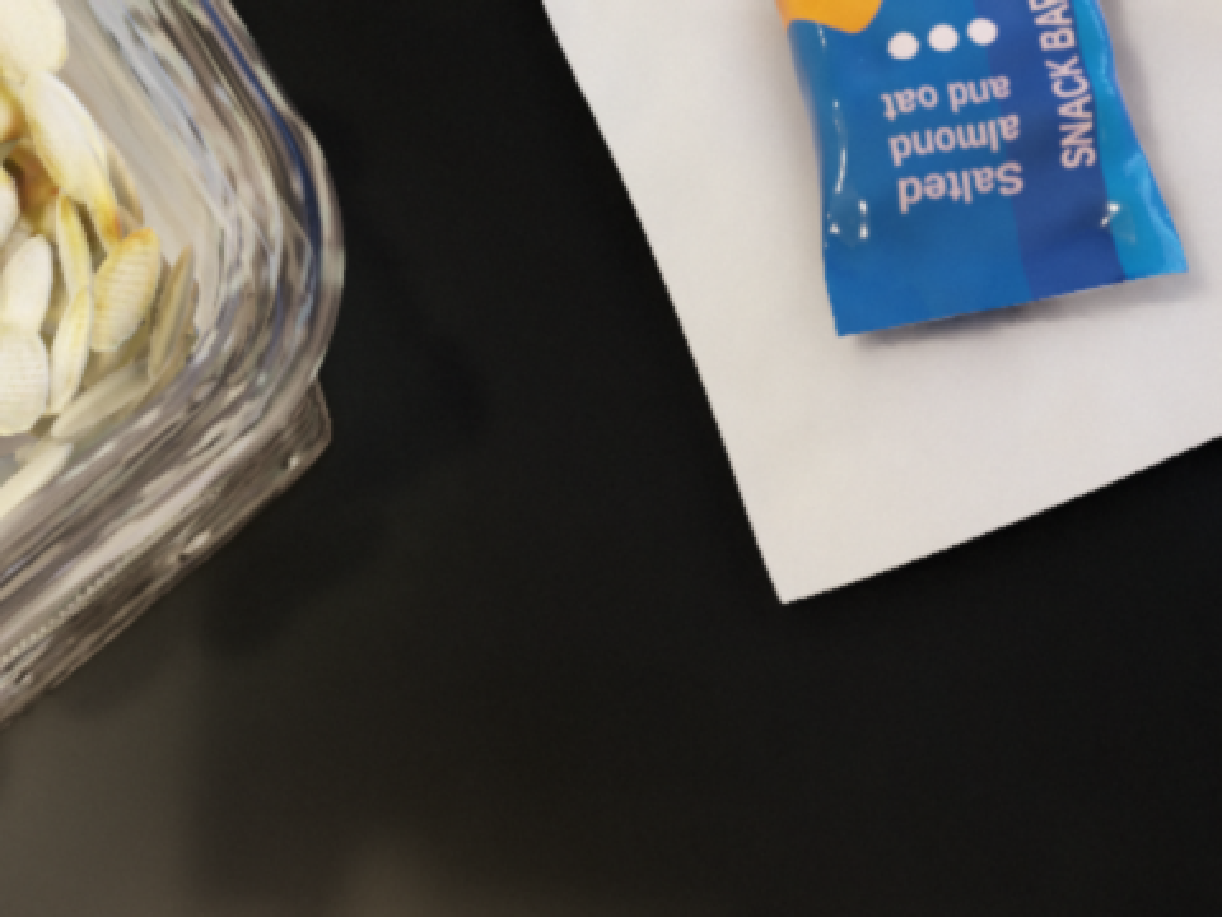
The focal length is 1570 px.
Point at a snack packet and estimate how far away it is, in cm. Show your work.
Pixel: (1014, 202)
Edges: (817, 167), (1127, 111)
Size in pixels = √((1127 - 817)² + (167 - 111)²) = 315 px
Actual size ≈ 4.1 cm
Distance from the camera = focal length · actual size / size in pixels = 1570 · 4.1 / 315 = 20.4 cm
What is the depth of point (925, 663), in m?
0.219
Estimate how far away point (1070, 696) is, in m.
0.217
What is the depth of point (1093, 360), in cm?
21.7
